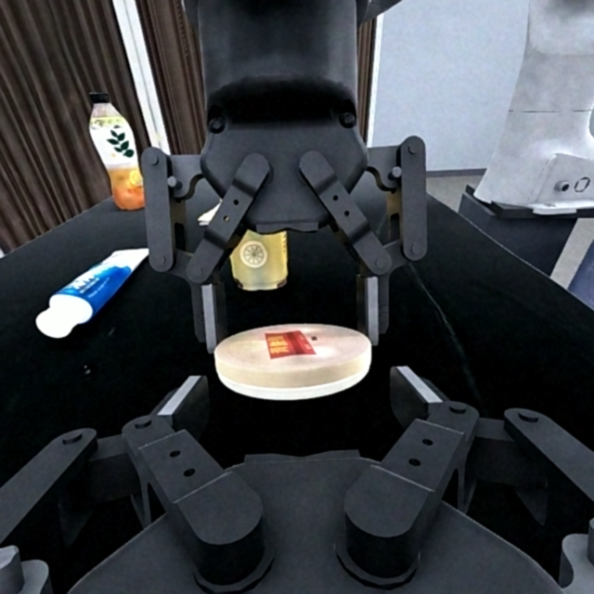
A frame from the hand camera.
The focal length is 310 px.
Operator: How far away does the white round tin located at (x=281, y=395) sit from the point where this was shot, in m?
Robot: 0.123 m
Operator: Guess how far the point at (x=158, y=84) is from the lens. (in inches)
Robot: 35.5 in
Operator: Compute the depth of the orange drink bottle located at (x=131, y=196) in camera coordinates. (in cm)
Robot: 60.5 cm
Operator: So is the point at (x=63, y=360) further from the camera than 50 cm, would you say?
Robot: no
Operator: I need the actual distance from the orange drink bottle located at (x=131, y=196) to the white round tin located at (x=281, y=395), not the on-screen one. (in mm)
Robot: 627 mm
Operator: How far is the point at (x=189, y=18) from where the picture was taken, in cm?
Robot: 14.7 cm
